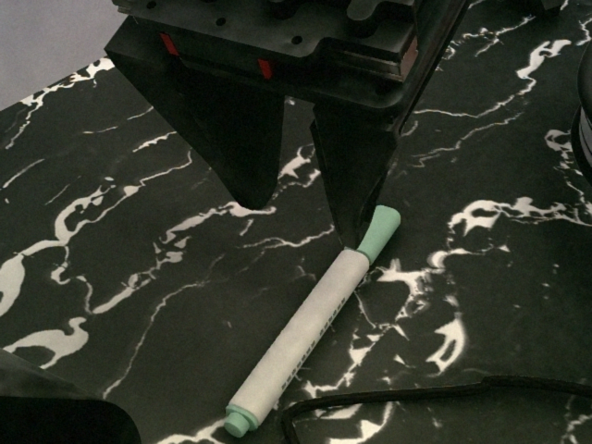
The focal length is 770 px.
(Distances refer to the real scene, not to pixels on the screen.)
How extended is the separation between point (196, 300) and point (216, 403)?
0.167 ft

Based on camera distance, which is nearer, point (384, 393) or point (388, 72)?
point (388, 72)

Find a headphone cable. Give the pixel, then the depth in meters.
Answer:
[437,393], 0.269 meters

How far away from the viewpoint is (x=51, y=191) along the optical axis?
1.202ft

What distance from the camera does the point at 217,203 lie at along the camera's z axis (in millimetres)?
355

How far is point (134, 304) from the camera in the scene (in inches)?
12.24

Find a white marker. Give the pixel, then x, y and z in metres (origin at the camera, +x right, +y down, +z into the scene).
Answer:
(317,307), at (0.008, 0.032, 0.292)

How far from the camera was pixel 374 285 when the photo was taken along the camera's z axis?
0.314m

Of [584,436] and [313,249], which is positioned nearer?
[584,436]

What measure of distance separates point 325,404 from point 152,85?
125mm

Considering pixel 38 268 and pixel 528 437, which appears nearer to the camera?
pixel 528 437

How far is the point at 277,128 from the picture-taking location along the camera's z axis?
25.5 cm

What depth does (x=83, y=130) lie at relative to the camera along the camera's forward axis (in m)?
0.402

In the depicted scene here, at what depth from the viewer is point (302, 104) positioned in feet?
1.350

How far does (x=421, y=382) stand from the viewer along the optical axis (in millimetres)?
278

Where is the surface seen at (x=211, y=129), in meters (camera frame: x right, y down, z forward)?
(-0.024, -0.027, 0.223)

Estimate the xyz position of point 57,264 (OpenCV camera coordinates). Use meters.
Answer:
(-0.101, 0.018, 0.330)

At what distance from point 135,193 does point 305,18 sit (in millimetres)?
209

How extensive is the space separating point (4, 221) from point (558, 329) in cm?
24.2
